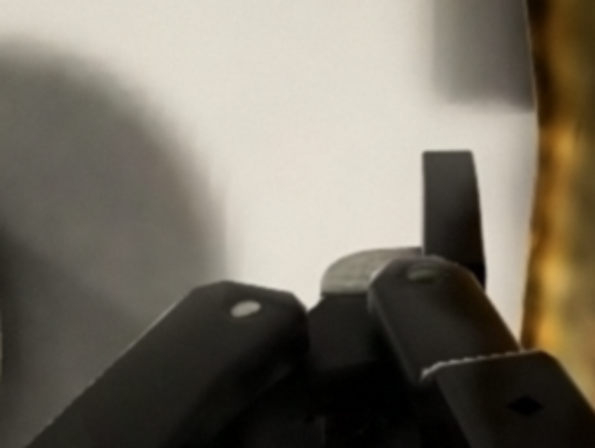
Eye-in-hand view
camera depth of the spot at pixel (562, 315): 24 cm.
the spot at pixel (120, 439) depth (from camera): 10 cm.
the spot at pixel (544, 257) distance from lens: 23 cm.
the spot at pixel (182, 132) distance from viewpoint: 23 cm.
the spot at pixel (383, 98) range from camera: 23 cm.
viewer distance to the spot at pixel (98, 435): 10 cm.
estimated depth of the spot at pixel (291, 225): 24 cm.
